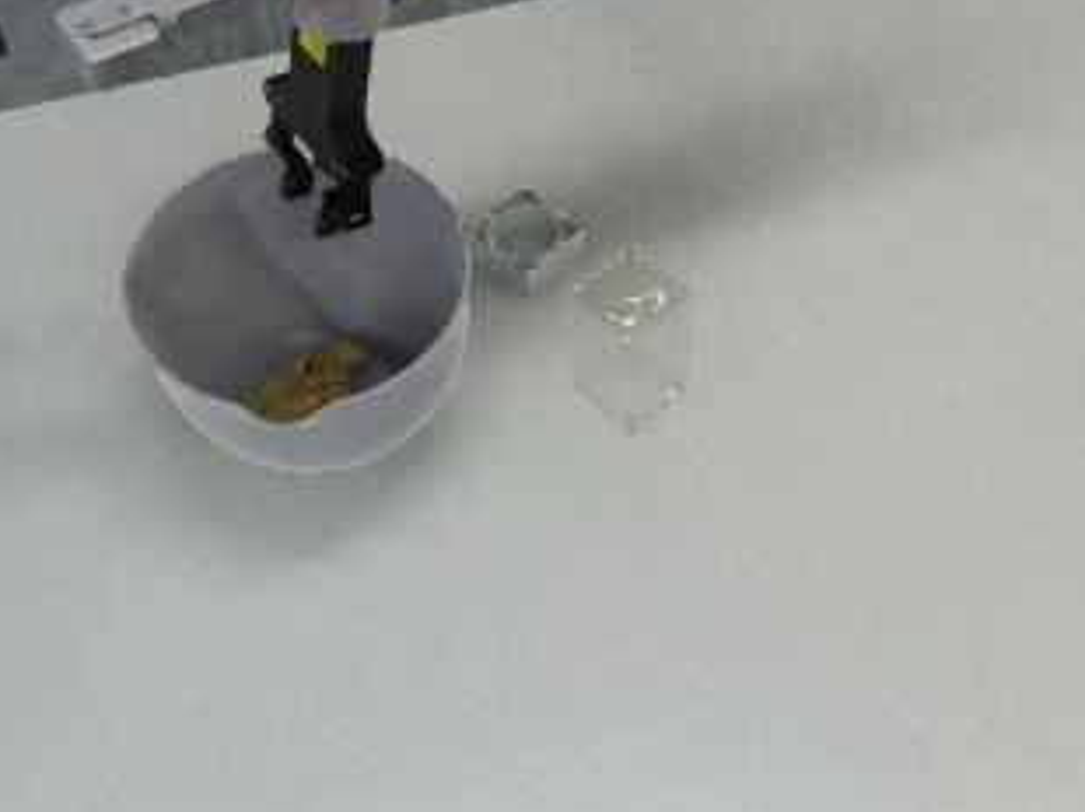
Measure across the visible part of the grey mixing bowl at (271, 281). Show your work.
Physical span ≈ 20.9 cm
Opposite edges: (123, 299), (468, 321)
Apparent span = √((468 - 123)² + (321 - 299)²) = 346 px
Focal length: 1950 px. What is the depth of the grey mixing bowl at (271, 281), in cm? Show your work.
Distance = focal length × physical span / apparent span = 1950 × 20.9 / 346 = 117.8 cm
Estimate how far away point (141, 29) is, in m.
0.987
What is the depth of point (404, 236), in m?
1.258
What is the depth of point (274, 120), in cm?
116.9
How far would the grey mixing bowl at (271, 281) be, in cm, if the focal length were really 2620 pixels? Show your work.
Distance = focal length × physical span / apparent span = 2620 × 20.9 / 346 = 158.3 cm
